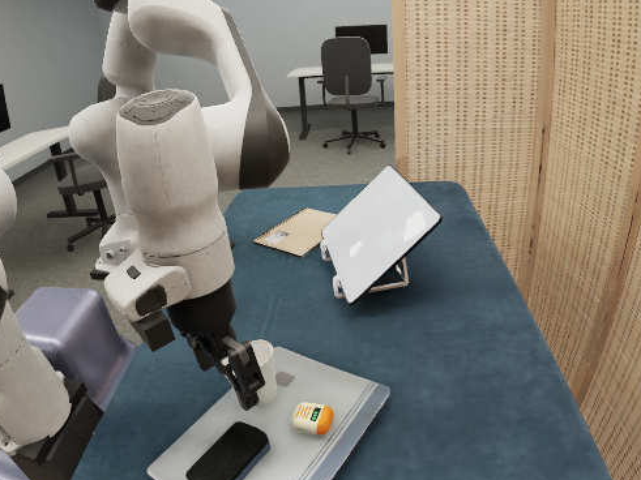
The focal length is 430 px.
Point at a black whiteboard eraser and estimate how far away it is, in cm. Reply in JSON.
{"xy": [227, 458], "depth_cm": 43.0}
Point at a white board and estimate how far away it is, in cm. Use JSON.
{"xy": [380, 210], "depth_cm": 85.1}
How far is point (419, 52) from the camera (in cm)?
123.3
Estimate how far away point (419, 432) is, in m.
0.513
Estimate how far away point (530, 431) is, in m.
0.497
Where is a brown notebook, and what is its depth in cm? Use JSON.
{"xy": [307, 227], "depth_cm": 106.0}
